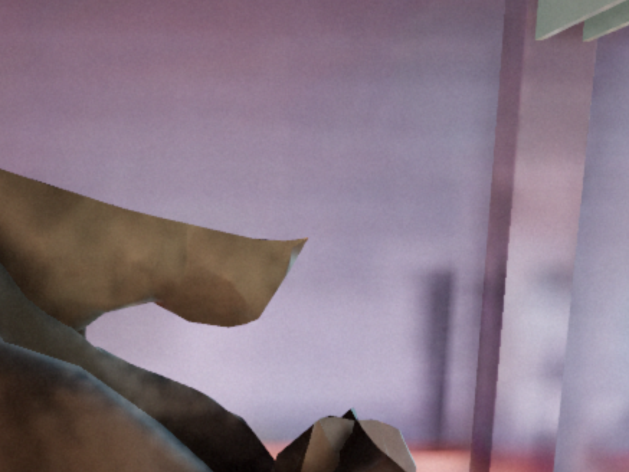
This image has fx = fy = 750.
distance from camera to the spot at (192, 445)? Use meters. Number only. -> 0.103
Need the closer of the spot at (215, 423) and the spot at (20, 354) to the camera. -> spot at (20, 354)
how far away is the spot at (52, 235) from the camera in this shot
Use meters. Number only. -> 0.099
